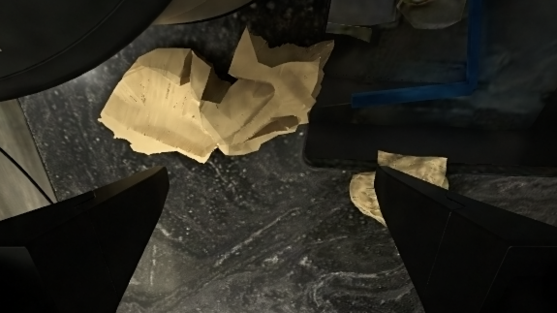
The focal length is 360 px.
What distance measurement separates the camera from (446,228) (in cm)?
9.8

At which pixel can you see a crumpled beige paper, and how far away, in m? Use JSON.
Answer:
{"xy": [141, 115], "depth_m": 0.221}

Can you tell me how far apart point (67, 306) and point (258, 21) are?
0.525ft

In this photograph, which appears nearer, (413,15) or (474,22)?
(474,22)

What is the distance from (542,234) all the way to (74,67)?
0.094 m

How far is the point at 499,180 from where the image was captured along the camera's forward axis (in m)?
0.286

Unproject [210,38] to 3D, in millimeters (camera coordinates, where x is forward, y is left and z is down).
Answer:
(201, 38, -66)

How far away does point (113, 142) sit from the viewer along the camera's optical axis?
240 millimetres

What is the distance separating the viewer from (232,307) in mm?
380

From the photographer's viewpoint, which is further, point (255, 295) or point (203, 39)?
point (255, 295)

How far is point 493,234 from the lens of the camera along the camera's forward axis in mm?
81

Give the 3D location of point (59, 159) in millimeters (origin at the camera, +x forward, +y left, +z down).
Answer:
(246, 150, 2)

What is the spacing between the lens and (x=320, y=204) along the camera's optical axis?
0.290 meters

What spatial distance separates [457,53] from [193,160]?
0.580 m

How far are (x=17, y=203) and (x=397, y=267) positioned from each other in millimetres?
1572

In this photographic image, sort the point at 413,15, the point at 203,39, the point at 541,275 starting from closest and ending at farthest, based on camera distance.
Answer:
the point at 541,275, the point at 203,39, the point at 413,15

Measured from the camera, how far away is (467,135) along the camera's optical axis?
0.556 meters

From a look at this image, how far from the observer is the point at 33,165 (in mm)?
1311
